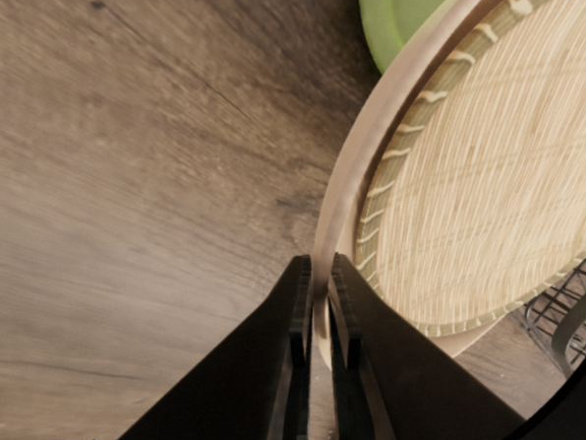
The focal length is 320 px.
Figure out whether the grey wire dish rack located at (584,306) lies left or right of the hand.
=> right
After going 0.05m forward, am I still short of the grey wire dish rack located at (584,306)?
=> Yes.
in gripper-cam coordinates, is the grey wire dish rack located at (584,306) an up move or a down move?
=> down
